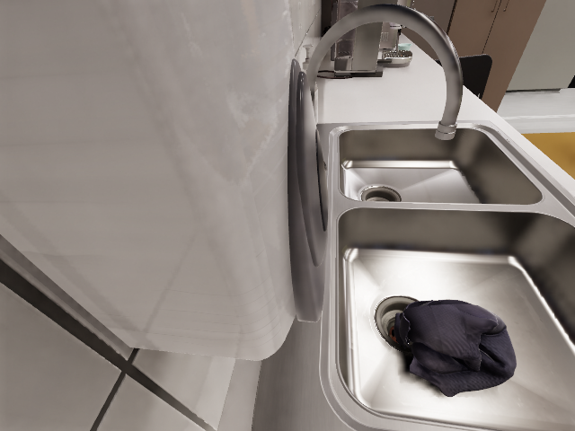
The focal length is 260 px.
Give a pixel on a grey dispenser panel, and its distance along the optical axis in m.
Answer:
[314, 221], 0.118 m

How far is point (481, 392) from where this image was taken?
0.397 m

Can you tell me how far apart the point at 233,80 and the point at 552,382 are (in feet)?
1.995

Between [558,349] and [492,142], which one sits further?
[492,142]

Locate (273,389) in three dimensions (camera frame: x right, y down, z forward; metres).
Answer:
(-0.016, 0.205, 0.309)

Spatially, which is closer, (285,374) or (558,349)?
(285,374)

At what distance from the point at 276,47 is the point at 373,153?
864 mm

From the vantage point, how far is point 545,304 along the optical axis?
1.598 feet

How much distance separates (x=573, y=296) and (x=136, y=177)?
27.11 inches

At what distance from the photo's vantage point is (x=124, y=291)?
0.106 m

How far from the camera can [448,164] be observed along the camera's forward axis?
849 millimetres

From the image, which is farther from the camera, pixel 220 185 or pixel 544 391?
pixel 544 391

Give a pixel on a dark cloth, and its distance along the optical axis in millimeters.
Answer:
(455, 338), 385 millimeters

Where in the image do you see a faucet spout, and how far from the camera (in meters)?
(447, 132), 0.336 meters

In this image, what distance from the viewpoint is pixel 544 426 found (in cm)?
36.2

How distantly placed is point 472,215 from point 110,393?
613 millimetres

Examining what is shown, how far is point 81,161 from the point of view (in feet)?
0.209

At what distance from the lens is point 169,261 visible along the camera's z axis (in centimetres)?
8.8

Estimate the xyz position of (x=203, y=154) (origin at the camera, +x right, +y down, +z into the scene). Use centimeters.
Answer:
(-2.0, -1.4, 6.1)

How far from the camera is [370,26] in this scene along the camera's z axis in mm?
1113
